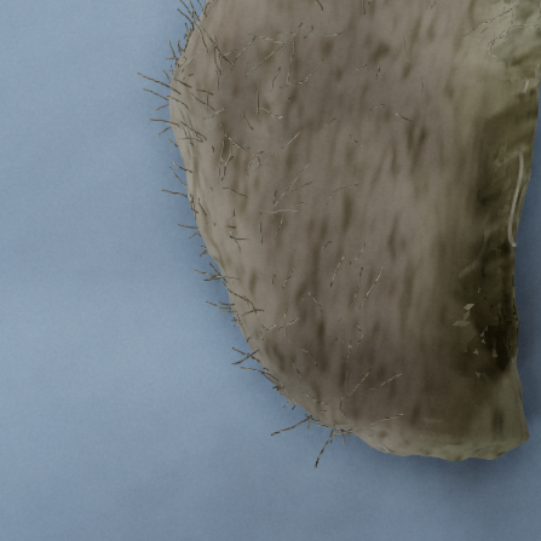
more distant: the brown hairy half-round chunk at (x=400, y=153) or the surface at (x=16, y=450): the surface at (x=16, y=450)
the surface at (x=206, y=537)/the surface at (x=390, y=98) farther from lens: the surface at (x=206, y=537)
nearer to lens (the surface at (x=311, y=537) / the surface at (x=349, y=92)): the surface at (x=349, y=92)
camera-to-surface at (x=502, y=140) distance: 0.138 meters
